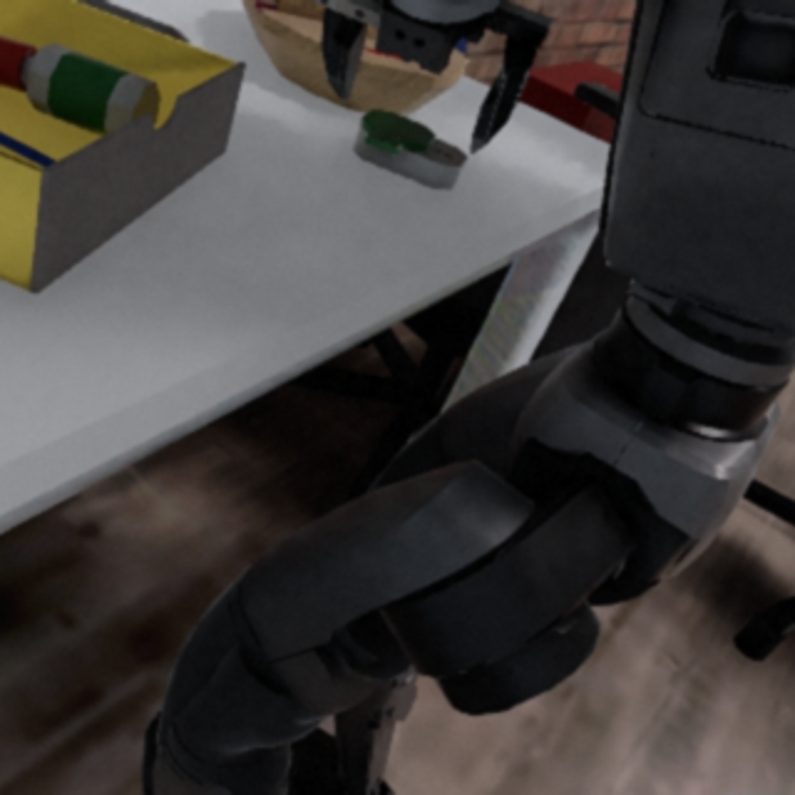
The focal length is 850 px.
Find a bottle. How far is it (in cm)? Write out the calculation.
Position in the image: (93, 88)
Edges: (76, 126), (101, 60)
Size in pixels = √((101 − 76)² + (126 − 60)²) = 71 px
True size ≈ 3.4 cm
Depth = focal length × true size ÷ size in pixels = 850 × 3.4 ÷ 71 = 40.7 cm
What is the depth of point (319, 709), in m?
0.49
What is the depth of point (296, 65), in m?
0.59
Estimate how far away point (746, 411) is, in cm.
41.3
